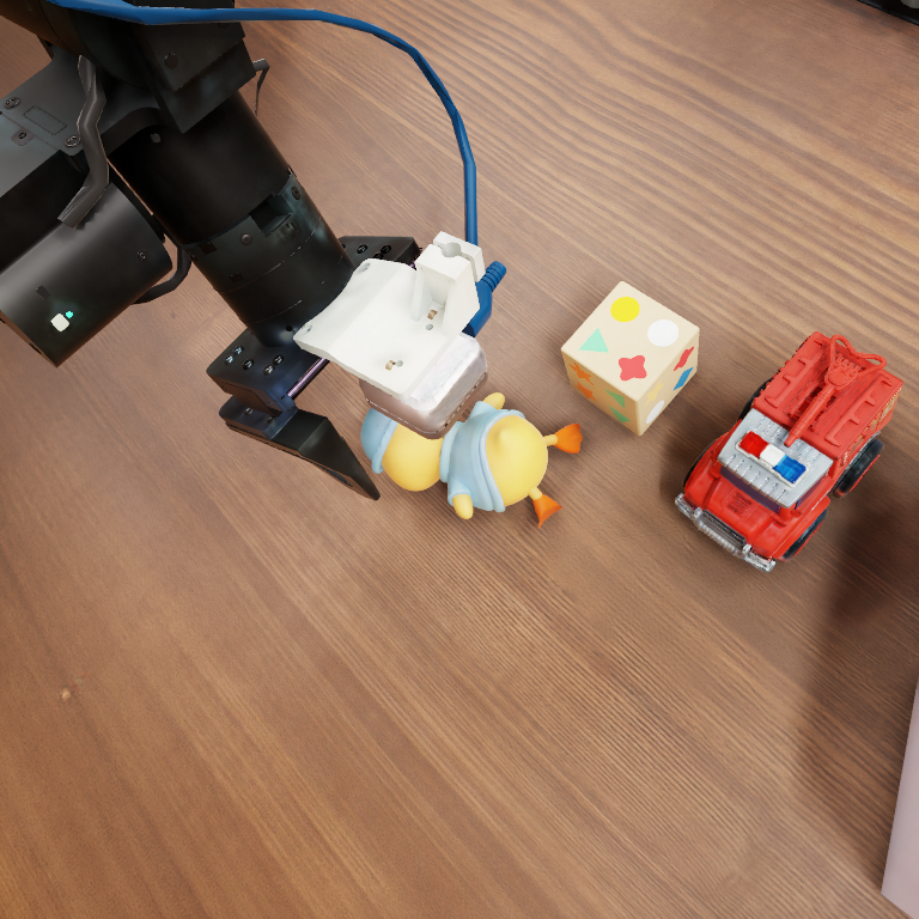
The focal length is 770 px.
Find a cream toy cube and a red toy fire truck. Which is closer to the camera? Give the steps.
Cream toy cube: pixel (628, 383), depth ≈ 38.1 cm
Red toy fire truck: pixel (804, 457), depth ≈ 33.0 cm
Depths: 33.0 < 38.1
Closer to the camera: red toy fire truck
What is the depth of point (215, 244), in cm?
30.6
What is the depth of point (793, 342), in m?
0.418
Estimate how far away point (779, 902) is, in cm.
33.7
